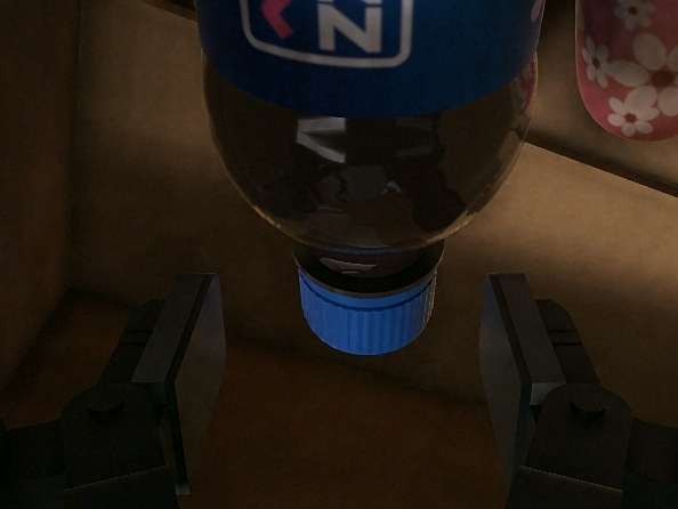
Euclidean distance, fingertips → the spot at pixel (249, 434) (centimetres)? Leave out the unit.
8.0
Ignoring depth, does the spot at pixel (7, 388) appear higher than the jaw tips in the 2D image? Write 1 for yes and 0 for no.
0
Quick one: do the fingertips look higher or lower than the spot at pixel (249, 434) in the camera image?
higher
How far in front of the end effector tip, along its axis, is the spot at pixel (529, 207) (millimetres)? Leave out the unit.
45
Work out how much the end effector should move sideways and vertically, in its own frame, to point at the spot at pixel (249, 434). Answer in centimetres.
2.9 left; 6.1 down
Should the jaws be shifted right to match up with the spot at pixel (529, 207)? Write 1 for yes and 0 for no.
1
